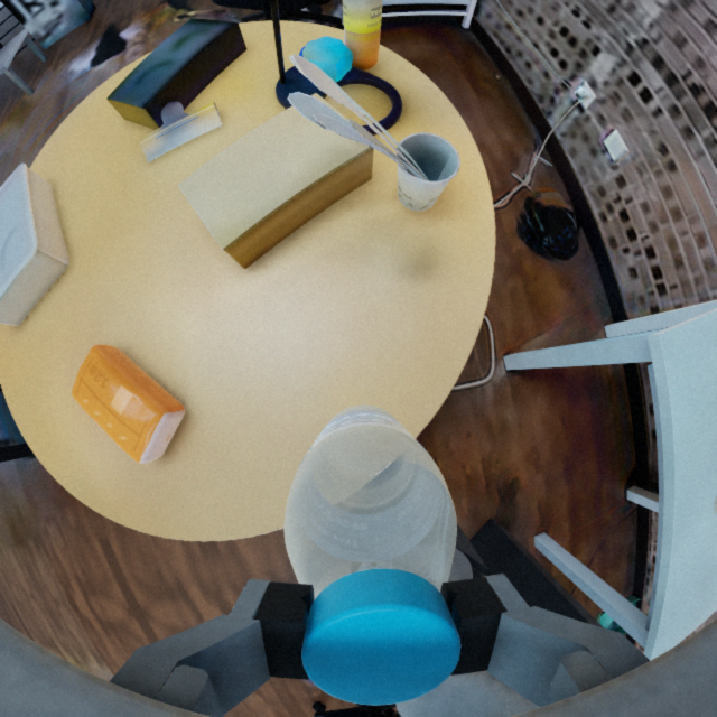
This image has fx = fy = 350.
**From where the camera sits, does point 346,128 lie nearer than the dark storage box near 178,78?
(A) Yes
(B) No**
(A)

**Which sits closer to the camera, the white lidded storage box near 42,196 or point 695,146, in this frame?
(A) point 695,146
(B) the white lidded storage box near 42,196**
(B)

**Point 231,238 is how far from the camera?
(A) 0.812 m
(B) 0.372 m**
(B)

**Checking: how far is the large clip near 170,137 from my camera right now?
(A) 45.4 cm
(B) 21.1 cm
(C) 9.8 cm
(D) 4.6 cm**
(A)

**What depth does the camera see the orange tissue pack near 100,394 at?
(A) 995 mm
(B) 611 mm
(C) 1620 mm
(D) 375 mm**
(D)

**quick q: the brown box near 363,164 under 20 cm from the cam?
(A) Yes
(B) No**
(B)

